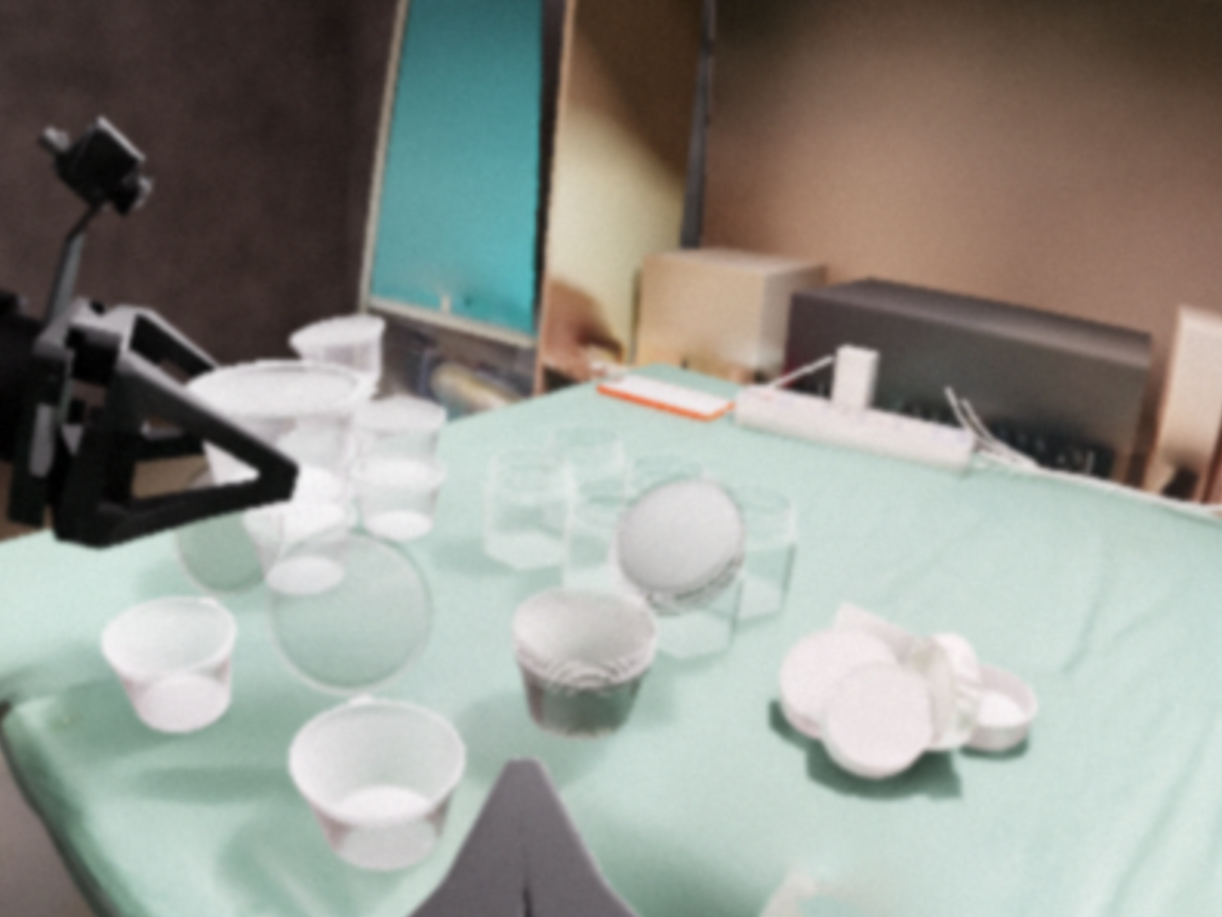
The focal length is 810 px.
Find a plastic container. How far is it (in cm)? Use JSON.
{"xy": [370, 610], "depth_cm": 33.2}
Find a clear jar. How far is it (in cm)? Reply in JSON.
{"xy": [524, 543], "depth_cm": 51.7}
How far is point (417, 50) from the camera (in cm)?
117.1
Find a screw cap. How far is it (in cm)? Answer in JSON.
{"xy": [869, 715], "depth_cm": 33.8}
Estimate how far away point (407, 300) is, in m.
1.293
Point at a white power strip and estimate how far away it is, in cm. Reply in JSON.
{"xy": [761, 410], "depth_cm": 80.8}
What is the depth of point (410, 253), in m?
1.267
